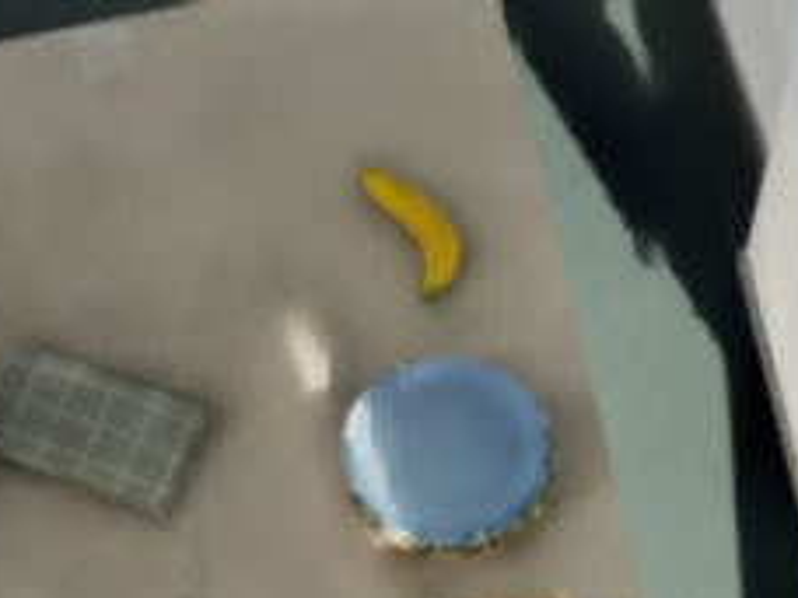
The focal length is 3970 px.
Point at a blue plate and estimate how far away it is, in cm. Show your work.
Position in the image: (477, 421)
Edges: (343, 449), (548, 449)
Apparent span = 548 - 343 = 205 px
Real span ≈ 19.0 cm
Depth = focal length × real span / apparent span = 3970 × 19.0 / 205 = 368.0 cm
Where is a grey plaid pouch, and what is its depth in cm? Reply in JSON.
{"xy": [138, 428], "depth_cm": 372.6}
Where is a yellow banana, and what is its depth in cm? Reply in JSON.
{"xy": [442, 236], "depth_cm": 380.9}
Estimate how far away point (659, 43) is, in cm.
485.2
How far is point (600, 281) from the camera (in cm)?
471.4
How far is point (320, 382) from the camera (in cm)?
377.9
